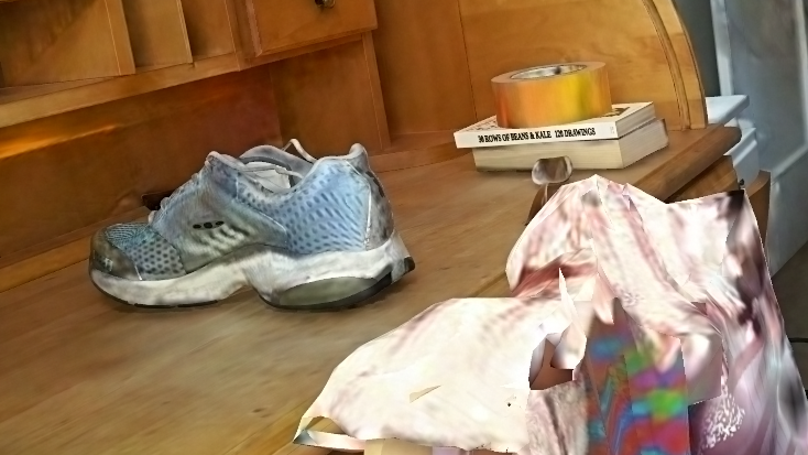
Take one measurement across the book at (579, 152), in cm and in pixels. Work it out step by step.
Actual size ~ 19.8 cm
Edge pixels: (476, 169), (668, 138)
Apparent size = sqrt((668 - 476)**2 + (169 - 138)**2) = 194 px
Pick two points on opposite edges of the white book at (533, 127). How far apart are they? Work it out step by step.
Actual size ~ 20.5 cm
Edge pixels: (454, 135), (655, 117)
Apparent size = sqrt((655 - 454)**2 + (135 - 117)**2) = 202 px
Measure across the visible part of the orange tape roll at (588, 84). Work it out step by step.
Actual size ~ 11.5 cm
Edge pixels: (494, 103), (608, 87)
Apparent size = sqrt((608 - 494)**2 + (103 - 87)**2) = 115 px
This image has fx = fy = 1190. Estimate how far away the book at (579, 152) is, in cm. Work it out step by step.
Depth = focal length * actual size / apparent size = 1190 * 19.8 / 194 = 121.5 cm
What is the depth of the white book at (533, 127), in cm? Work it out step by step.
Depth = focal length * actual size / apparent size = 1190 * 20.5 / 202 = 120.8 cm
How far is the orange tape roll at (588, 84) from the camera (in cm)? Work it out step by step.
Depth = focal length * actual size / apparent size = 1190 * 11.5 / 115 = 119.0 cm
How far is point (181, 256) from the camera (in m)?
0.837
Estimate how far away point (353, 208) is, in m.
0.787
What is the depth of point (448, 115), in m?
1.411
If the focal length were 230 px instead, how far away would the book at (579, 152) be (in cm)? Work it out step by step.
Depth = focal length * actual size / apparent size = 230 * 19.8 / 194 = 23.5 cm
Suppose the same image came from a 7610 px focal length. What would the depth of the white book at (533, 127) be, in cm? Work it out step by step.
Depth = focal length * actual size / apparent size = 7610 * 20.5 / 202 = 772.3 cm
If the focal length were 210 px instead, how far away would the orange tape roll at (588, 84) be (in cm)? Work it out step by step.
Depth = focal length * actual size / apparent size = 210 * 11.5 / 115 = 21.0 cm
